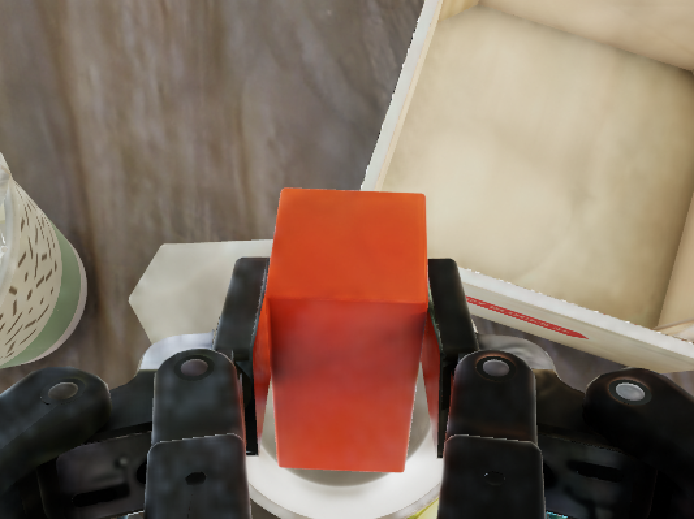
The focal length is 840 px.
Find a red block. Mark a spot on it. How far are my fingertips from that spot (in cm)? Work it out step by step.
Where the fingertips would meet: pixel (345, 294), depth ≈ 17.1 cm
Red block: pixel (353, 267), depth ≈ 15.0 cm
Ahead = object depth − fingertip depth = 15.0 − 17.1 = -2.1 cm
Right of the fingertips ≈ 0.1 cm
Down from the fingertips ≈ -0.6 cm
Distance = √(ahead² + right² + down²) = √((-2.1)² + 0.1² + (-0.6)²) = 2.2 cm
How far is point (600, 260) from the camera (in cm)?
33.7
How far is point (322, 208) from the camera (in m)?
0.160
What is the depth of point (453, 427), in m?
0.113
